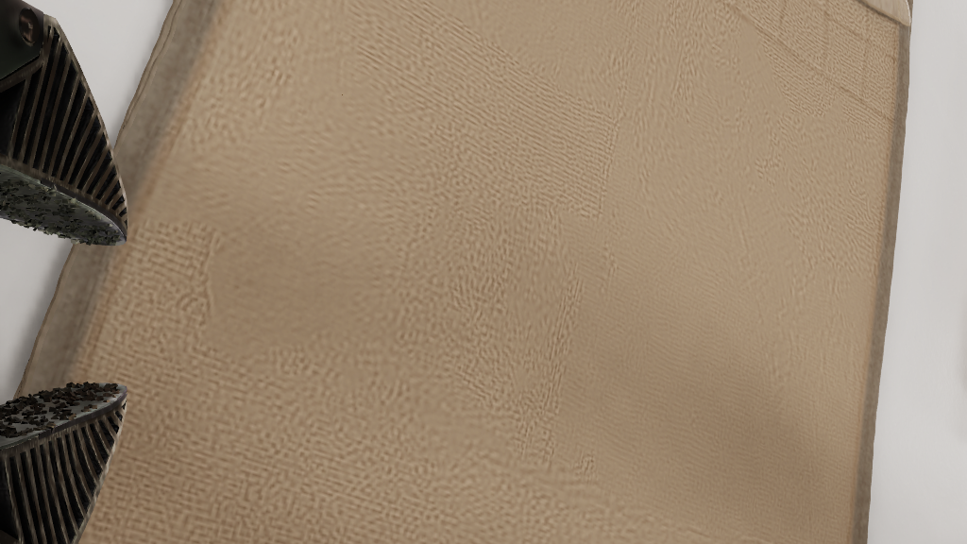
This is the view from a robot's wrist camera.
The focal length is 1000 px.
What is the current distance between the fingertips and the spot at pixel column 191, row 273 (inches)? No need to be exact. Answer in JSON.
=> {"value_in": 3}
How far to go forward till I'm level with the spot at pixel column 913, row 247 (inches)? No need to be exact. Answer in JSON.
=> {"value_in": 12}
from the fingertips, is the spot at pixel column 805, row 324 under 5.5 in away
Answer in JSON.
=> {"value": false}
